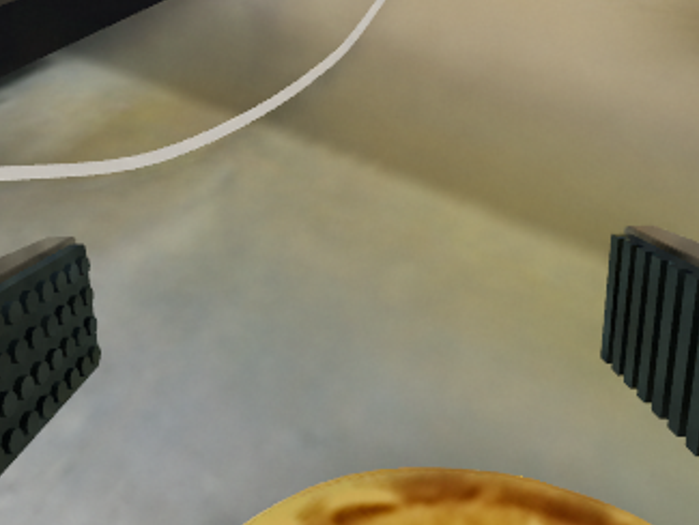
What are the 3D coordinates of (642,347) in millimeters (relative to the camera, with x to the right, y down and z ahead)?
(43, 12, 87)

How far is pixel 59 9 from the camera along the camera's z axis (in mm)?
283

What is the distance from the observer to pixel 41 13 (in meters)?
0.276

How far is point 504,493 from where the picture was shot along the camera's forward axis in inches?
4.51

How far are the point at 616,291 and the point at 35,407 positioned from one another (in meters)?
0.089

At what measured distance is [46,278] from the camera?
8.4cm

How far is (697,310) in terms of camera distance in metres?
0.074

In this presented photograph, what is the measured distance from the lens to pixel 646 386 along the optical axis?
0.087 metres

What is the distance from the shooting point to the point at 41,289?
8.1 centimetres

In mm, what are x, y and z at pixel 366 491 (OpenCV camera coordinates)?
(3, 43, 115)

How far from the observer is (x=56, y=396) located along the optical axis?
0.279 feet

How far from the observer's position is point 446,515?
0.372 ft

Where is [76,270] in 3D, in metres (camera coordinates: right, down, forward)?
(-0.043, 0.001, 0.091)

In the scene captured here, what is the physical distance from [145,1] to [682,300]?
1.101 ft
